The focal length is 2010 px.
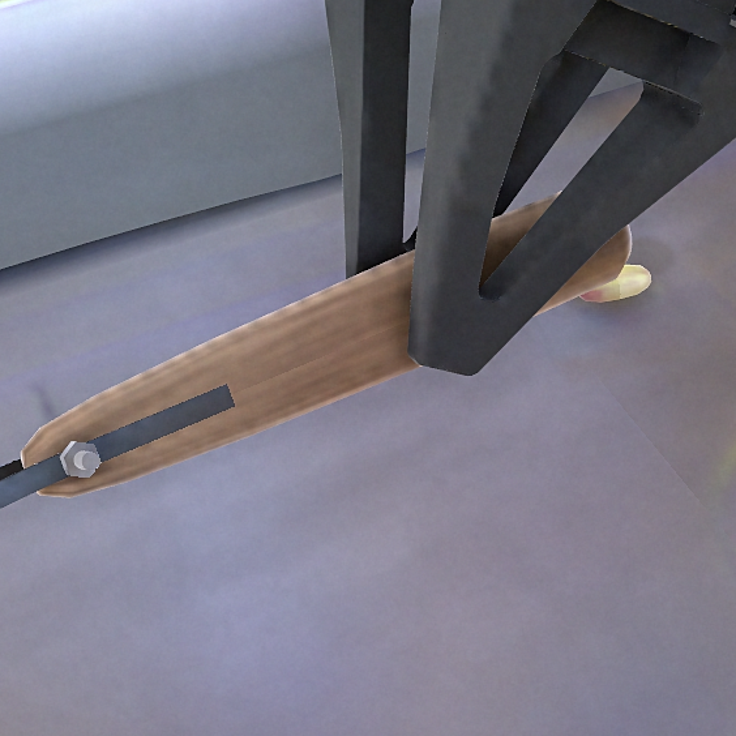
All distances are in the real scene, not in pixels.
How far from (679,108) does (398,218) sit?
0.053m

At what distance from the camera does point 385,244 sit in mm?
360

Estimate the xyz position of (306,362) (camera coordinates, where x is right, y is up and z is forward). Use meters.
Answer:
(-0.011, 0.001, 0.340)

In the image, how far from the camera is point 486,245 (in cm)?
33.9

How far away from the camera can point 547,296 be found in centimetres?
35.2

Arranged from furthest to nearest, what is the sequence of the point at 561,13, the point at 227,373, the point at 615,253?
the point at 615,253 > the point at 227,373 > the point at 561,13

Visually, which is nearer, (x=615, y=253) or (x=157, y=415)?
(x=157, y=415)

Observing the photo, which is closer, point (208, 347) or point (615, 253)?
point (208, 347)

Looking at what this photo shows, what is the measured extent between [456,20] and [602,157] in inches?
1.77

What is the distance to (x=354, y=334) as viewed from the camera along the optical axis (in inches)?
13.52

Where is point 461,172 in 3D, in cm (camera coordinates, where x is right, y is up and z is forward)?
(1.5, 3.2, 32.7)

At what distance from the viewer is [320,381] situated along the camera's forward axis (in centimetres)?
34.2

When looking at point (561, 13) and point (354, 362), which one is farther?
point (354, 362)

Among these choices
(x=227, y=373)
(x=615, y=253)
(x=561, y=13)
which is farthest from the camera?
(x=615, y=253)

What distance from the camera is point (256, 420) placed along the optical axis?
13.31 inches

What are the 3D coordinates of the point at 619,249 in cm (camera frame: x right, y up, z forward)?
(4.6, 2.1, 36.5)

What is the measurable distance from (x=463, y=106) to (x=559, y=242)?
3.7cm

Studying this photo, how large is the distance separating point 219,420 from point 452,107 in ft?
0.212

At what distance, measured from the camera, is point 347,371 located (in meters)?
0.344

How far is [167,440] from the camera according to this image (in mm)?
332

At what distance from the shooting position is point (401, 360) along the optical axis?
0.349 meters

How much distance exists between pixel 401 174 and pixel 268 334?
41mm
